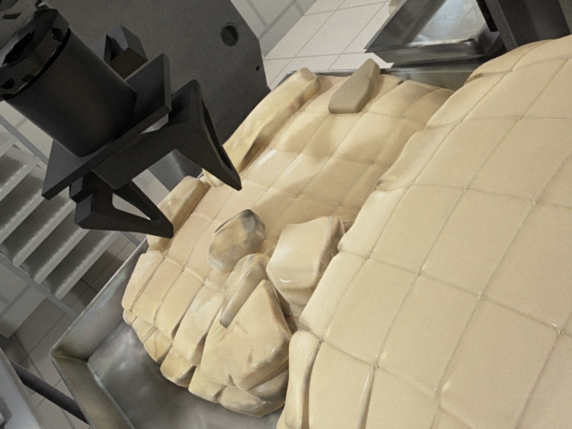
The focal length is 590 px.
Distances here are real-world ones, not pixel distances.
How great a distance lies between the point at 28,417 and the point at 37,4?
1046 mm

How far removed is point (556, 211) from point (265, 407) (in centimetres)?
22.3

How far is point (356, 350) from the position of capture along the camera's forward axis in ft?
0.950

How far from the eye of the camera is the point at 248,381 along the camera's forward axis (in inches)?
14.85

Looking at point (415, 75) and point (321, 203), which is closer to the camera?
point (321, 203)

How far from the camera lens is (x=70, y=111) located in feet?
1.112

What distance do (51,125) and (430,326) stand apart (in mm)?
240

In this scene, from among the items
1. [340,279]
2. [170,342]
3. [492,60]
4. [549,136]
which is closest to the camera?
[549,136]

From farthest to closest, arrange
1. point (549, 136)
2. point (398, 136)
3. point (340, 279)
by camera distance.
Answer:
point (398, 136) → point (340, 279) → point (549, 136)

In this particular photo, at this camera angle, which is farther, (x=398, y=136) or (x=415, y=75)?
(x=415, y=75)

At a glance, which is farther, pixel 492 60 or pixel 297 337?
pixel 492 60

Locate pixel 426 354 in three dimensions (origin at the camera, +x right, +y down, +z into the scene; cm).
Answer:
(6.1, 6.1, 25.5)

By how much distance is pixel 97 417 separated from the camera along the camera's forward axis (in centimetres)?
45.5

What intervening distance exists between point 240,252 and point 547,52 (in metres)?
0.243

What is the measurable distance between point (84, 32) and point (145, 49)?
70mm

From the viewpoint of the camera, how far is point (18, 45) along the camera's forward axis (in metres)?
0.349

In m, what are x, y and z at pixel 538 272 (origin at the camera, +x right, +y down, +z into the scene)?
(0.104, 0.024, 0.241)

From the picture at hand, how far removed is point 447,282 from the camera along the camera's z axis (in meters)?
0.272

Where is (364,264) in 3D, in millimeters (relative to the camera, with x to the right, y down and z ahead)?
(43, 27, 325)

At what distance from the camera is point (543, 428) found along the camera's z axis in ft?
0.670

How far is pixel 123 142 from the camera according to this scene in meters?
0.353

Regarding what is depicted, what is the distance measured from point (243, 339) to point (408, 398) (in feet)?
0.514

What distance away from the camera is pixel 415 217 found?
31.5cm
